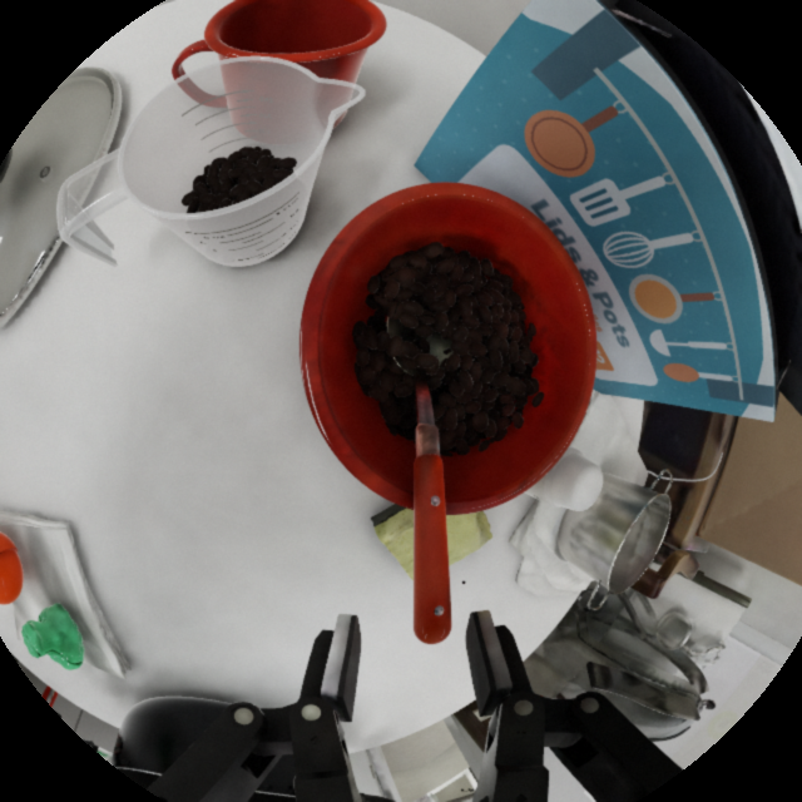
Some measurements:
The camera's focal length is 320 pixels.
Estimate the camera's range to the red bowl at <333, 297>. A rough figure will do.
13 centimeters

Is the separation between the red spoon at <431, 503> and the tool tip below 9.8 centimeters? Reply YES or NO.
YES

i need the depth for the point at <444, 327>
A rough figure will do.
17 centimeters

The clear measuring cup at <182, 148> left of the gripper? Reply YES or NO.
YES

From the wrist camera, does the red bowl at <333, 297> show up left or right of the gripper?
left

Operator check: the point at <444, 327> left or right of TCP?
right

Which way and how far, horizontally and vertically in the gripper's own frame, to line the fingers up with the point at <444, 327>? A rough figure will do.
right by 2 centimeters; up by 11 centimeters

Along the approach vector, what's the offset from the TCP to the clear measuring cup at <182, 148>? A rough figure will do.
3 centimeters

